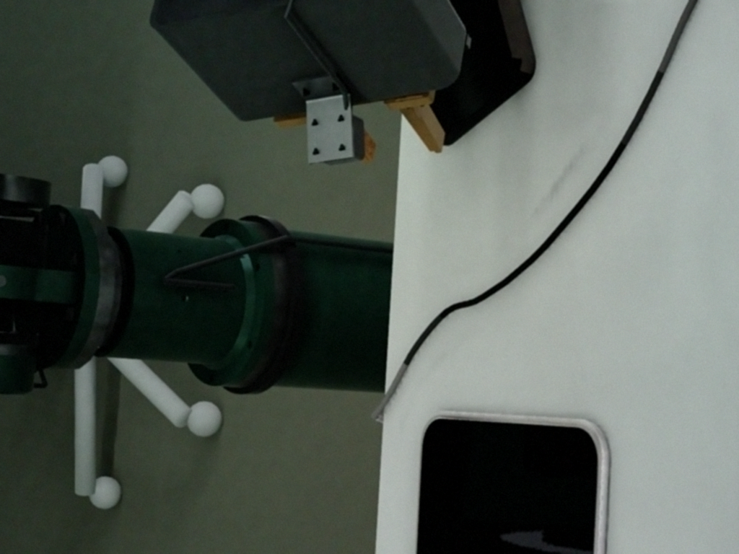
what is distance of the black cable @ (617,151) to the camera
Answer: Approximately 94.4 centimeters
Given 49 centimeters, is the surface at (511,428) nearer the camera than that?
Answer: No
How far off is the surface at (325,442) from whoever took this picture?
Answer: Approximately 246.1 centimeters
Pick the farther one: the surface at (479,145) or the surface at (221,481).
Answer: The surface at (221,481)
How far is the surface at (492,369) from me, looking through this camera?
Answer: Approximately 102.3 centimeters
